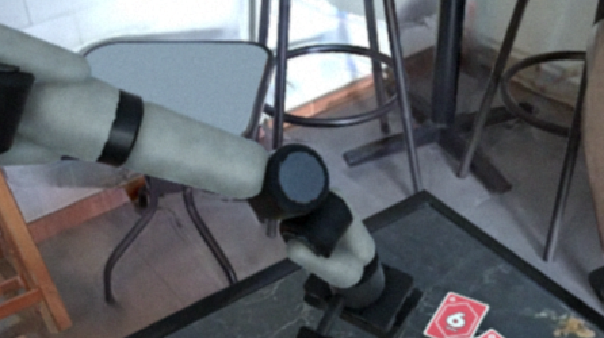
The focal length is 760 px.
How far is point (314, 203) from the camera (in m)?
0.67
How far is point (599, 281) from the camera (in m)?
0.47
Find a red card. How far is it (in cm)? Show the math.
Pixel: (455, 321)
Edges: (437, 309), (476, 331)
Size in pixels = √((476 - 437)² + (331 - 309)²) = 45 px
Actual size ≈ 5.5 cm
Depth = focal length · actual size / size in pixels = 760 · 5.5 / 45 = 92.9 cm
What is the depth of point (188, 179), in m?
0.64
